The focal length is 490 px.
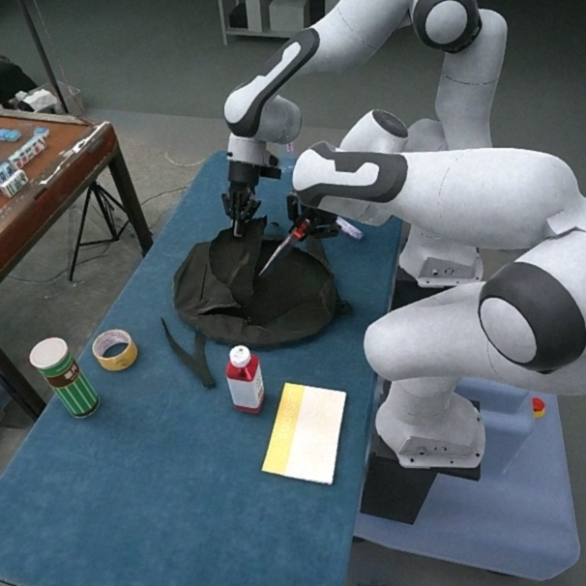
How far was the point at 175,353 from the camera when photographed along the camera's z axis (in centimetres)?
118.1

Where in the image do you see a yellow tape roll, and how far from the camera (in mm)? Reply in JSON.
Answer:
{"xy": [98, 348], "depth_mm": 1174}

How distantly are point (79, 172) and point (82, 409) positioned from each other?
1080 mm

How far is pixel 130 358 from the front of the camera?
116.4 centimetres

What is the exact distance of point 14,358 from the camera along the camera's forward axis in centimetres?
215.8

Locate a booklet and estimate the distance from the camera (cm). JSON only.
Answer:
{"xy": [314, 425], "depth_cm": 104.4}

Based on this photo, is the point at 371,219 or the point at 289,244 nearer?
the point at 371,219

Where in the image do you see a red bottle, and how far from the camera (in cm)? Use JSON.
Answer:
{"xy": [249, 393], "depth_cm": 101.0}

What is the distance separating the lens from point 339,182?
65.8 cm

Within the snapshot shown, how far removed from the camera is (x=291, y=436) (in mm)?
1032

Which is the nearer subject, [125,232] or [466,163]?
[466,163]

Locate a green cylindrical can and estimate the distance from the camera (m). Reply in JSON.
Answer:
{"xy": [64, 378], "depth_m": 0.979}

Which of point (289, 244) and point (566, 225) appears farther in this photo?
point (289, 244)

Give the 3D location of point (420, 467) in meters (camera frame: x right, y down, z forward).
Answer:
(0.254, 0.348, 0.970)

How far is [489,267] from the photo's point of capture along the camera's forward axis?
242.4cm

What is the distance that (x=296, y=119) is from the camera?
1.061 metres

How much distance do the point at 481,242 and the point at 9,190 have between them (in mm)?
1612

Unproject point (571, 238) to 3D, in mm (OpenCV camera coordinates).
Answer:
(255, -50, 444)

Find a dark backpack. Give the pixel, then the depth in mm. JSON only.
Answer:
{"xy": [272, 304], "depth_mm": 1284}

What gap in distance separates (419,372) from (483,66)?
23.30 inches

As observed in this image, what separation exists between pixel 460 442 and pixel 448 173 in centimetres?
60.1

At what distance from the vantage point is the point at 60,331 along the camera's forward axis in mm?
2250
